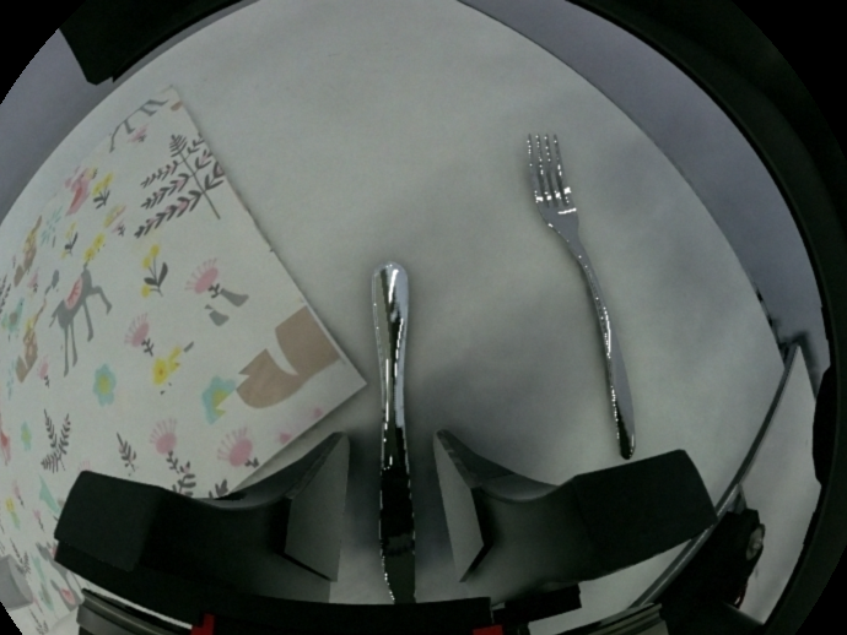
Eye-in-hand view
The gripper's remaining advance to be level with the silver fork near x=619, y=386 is 0.010m.
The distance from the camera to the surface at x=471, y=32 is 0.197m.
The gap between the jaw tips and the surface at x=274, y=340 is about 0.069m.
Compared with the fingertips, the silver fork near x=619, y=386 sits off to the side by 0.120m right.
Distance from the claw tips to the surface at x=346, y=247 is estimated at 0.093m.
